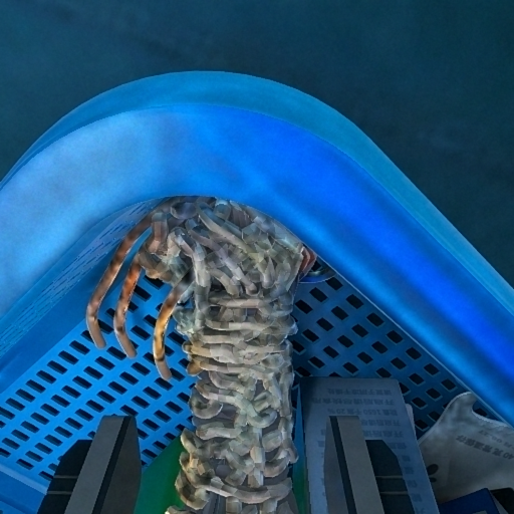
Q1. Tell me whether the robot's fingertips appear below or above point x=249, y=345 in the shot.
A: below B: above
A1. A

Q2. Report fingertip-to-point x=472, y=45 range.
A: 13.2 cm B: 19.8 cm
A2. A

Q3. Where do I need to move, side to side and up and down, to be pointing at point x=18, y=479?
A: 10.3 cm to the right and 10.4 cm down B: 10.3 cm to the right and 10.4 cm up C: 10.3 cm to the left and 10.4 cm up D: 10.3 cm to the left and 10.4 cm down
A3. D

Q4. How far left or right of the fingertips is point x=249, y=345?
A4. 0.3 cm to the right

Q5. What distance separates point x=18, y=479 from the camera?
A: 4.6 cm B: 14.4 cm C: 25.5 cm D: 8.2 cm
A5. C

